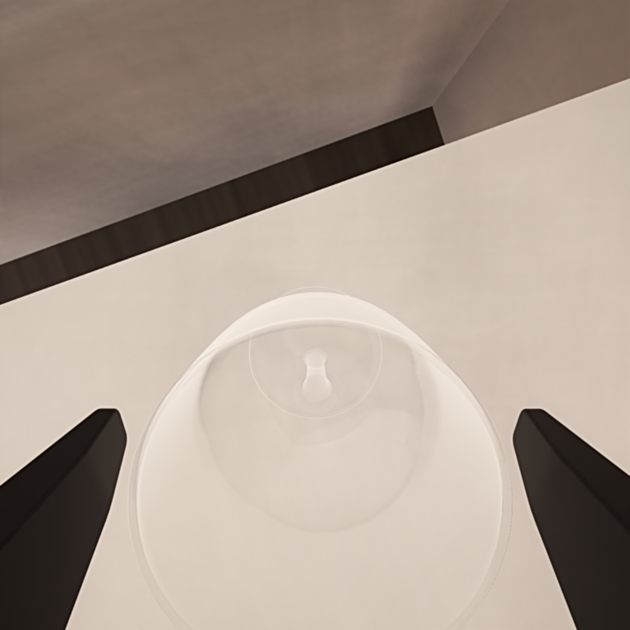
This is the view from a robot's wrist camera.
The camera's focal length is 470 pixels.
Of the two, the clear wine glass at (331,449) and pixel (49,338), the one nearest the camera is the clear wine glass at (331,449).
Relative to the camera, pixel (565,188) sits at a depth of 189mm.
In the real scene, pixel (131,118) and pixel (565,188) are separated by 460mm, point to point.
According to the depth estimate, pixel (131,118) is 500mm from the camera.
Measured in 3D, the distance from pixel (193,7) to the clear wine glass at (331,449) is 370mm.
